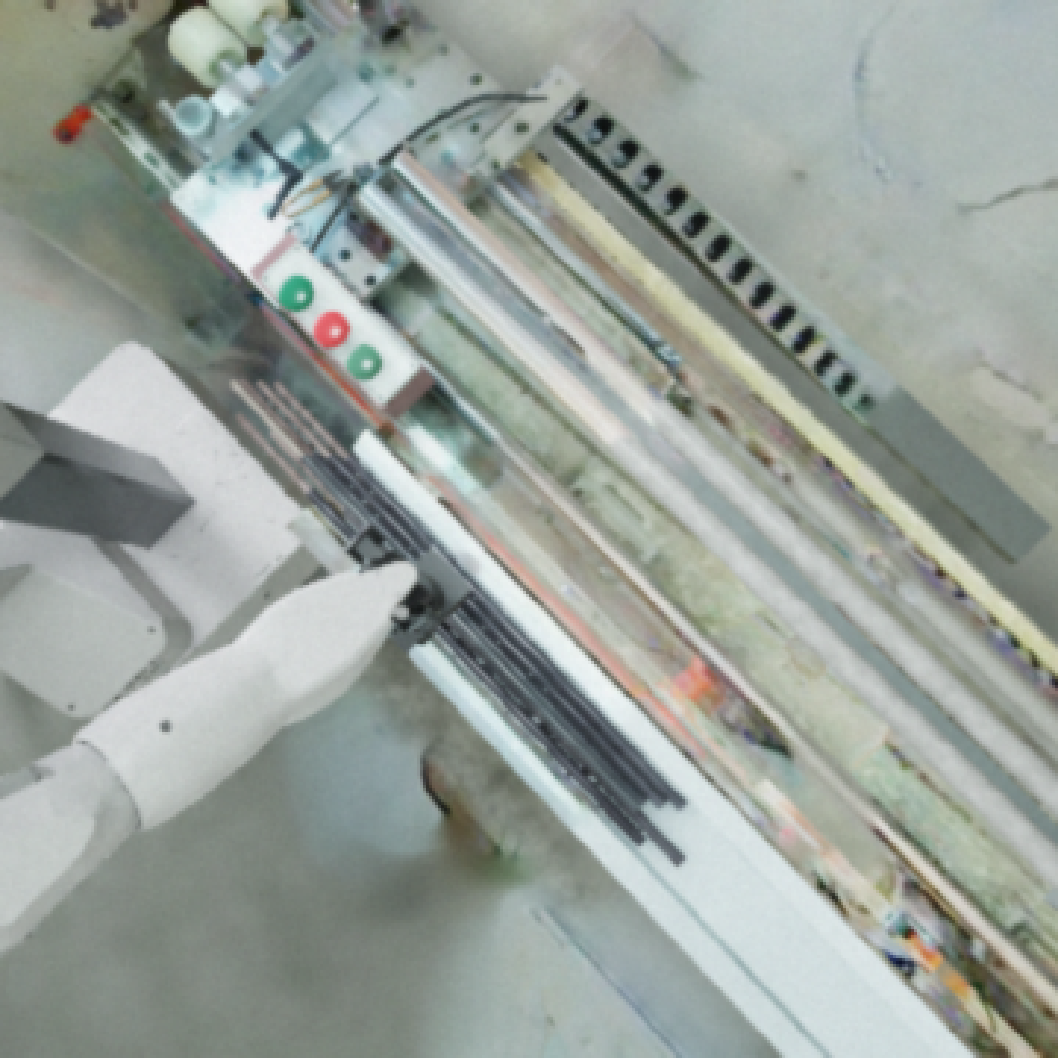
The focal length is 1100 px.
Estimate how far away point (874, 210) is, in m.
2.119
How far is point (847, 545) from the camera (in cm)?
135.1
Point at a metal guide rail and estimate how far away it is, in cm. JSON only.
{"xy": [950, 889], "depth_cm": 128.8}
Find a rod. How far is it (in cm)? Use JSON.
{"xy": [495, 689], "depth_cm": 131.0}
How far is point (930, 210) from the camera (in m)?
2.109
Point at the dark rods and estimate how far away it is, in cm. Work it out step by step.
Position in the image: (562, 680)
Endpoints: (274, 382), (683, 807)
Size in pixels = √((683 - 274)² + (807 - 382)²) = 590 px
True size ≈ 72.0 cm
Distance from the camera = focal length × true size / size in pixels = 1100 × 72.0 / 590 = 134.2 cm
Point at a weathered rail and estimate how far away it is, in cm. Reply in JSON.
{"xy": [536, 577], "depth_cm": 143.2}
